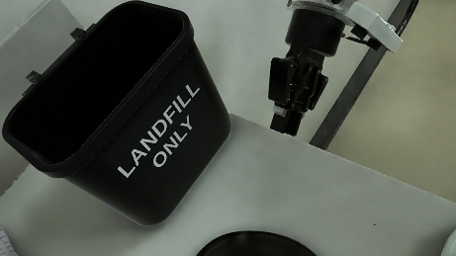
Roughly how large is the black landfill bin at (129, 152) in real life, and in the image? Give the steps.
Real span ~ 17.5 cm
Opposite edges: (71, 182), (190, 22)
Span in pixels = sqrt((190 - 71)**2 + (182 - 22)**2) = 199 px
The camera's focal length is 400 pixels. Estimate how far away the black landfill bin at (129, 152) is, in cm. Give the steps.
Depth = focal length * real span / span in pixels = 400 * 17.5 / 199 = 35.2 cm
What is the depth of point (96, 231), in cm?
47.3
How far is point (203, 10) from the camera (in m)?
0.765
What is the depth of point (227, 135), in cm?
47.2
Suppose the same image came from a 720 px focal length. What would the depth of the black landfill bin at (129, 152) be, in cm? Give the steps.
Depth = focal length * real span / span in pixels = 720 * 17.5 / 199 = 63.3 cm
